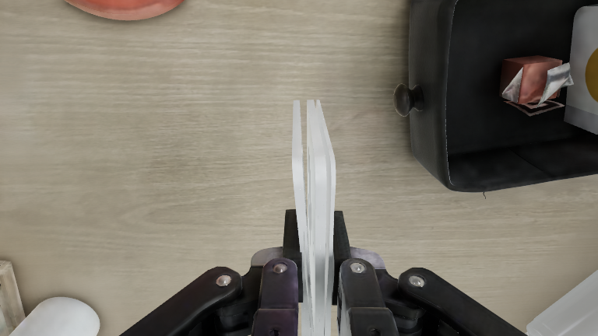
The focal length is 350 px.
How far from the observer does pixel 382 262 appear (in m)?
0.129

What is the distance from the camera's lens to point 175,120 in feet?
0.969

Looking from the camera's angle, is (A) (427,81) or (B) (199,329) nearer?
(B) (199,329)

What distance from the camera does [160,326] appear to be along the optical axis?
0.313 ft

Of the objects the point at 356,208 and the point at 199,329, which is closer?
the point at 199,329

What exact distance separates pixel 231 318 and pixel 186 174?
22.1 centimetres

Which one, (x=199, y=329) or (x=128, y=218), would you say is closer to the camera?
(x=199, y=329)

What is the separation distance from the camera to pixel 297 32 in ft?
0.887

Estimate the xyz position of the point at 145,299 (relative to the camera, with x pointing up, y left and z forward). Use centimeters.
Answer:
(-14.1, 16.4, 37.5)

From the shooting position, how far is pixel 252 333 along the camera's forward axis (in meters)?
0.089

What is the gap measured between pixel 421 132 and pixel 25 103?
318 mm

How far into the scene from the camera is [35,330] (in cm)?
32.3

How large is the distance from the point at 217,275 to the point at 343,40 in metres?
0.218

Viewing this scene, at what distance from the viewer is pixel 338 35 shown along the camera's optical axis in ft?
0.893

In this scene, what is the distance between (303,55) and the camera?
277mm

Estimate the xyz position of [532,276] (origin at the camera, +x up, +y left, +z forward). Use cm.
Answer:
(-11.8, -25.2, 38.0)

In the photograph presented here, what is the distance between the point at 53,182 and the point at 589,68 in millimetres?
447
